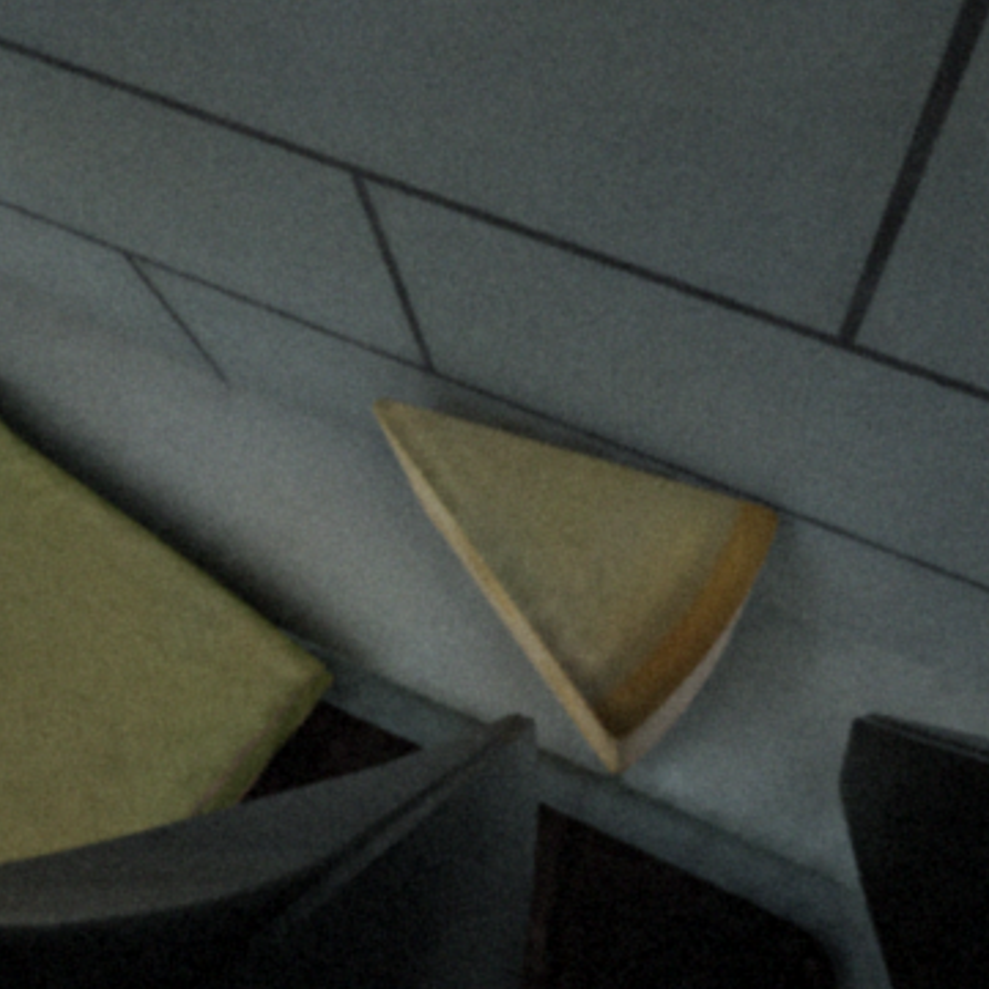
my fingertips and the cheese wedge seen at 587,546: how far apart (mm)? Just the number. 30
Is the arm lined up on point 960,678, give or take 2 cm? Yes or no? no
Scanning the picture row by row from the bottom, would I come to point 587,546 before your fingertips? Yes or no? no
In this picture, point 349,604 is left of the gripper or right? left
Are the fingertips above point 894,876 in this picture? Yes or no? yes
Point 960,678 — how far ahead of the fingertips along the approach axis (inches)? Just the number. 1.4
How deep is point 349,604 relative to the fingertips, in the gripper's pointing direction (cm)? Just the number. 4.8
